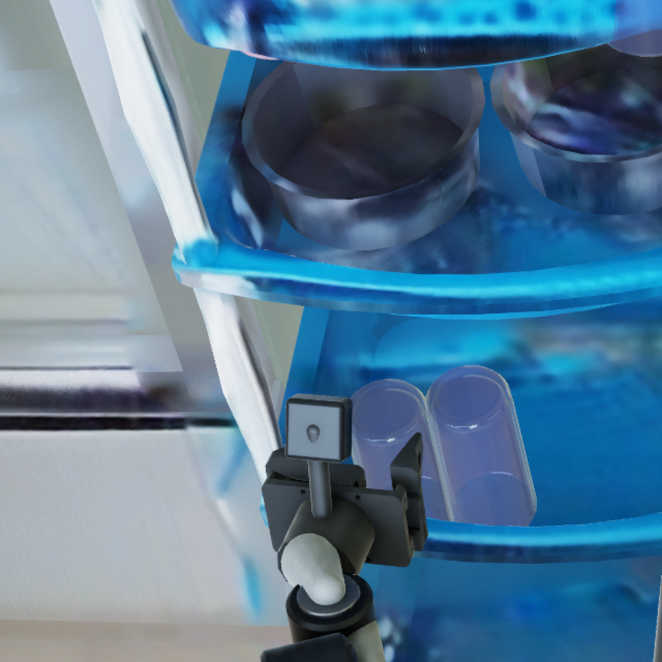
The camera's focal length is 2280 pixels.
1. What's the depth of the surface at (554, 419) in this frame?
Around 179 cm.
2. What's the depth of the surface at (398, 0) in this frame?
Around 131 cm.
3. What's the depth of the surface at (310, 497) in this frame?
Around 155 cm.
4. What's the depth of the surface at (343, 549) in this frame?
Around 154 cm.
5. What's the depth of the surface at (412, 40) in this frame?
Around 134 cm.
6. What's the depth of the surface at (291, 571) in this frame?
Around 152 cm.
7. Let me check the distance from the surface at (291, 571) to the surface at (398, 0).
Around 41 cm.
